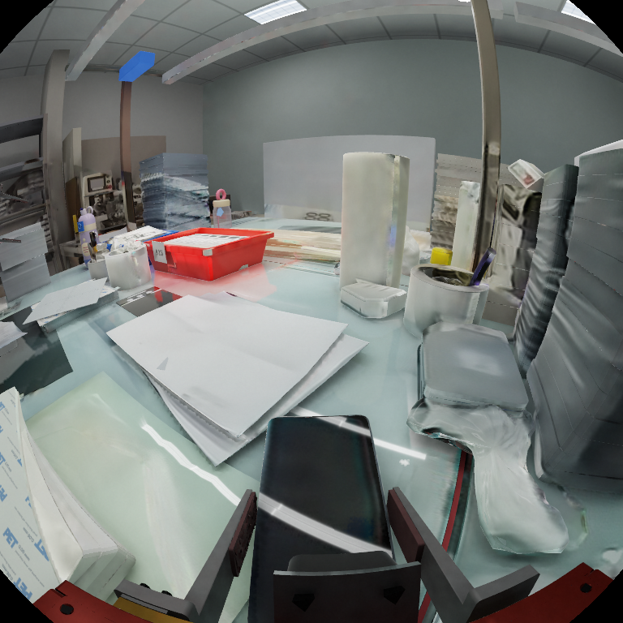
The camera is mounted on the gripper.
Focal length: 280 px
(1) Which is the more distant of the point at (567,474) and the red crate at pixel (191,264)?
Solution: the red crate at pixel (191,264)
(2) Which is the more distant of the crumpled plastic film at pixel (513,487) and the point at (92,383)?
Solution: the point at (92,383)
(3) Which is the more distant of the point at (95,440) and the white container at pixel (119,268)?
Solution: the white container at pixel (119,268)
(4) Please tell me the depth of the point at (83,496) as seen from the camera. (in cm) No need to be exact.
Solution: approx. 13 cm
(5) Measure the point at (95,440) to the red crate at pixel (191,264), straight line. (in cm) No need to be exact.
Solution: approx. 44 cm
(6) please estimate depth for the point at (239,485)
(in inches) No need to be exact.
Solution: approx. 7 in
